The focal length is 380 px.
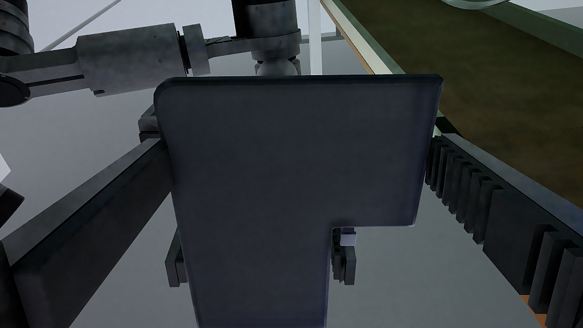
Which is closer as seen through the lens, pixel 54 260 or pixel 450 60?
pixel 54 260

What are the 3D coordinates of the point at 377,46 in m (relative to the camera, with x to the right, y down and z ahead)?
(0.164, -0.224, 0.726)

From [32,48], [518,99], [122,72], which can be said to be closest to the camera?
[122,72]

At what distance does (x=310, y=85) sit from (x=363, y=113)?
15 millimetres

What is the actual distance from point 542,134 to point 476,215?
1.741ft

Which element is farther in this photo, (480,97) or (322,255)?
(480,97)

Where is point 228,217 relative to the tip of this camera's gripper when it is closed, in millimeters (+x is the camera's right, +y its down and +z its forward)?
(-20, 16, 6)

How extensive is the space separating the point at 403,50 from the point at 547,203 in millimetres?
822

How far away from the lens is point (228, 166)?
96 millimetres

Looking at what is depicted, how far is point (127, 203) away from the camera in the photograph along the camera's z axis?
2.76 inches

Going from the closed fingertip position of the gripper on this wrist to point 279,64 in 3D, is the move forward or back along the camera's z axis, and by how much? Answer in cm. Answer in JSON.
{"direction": "forward", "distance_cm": 25.7}

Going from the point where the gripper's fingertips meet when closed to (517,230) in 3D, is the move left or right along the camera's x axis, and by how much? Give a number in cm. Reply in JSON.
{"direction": "right", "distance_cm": 3.2}

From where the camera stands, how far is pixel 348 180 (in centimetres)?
9.9

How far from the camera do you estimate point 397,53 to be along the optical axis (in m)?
0.804

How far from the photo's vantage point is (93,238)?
0.058 m

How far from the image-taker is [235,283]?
4.60 inches

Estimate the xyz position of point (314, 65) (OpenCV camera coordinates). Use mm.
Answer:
(87, -372, 1427)

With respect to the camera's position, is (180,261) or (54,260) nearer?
(54,260)

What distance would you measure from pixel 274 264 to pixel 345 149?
4.3cm

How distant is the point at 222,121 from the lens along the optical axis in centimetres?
9.0

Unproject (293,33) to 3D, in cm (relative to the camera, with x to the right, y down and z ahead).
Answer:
(0.2, -13.4, 38.9)

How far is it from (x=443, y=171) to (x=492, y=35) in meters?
0.916

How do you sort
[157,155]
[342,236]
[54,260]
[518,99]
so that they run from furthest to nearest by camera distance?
[518,99]
[342,236]
[157,155]
[54,260]

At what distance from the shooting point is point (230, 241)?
10.8cm

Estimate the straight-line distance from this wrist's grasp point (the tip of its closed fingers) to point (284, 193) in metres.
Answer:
0.010

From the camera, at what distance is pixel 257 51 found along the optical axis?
1.303ft
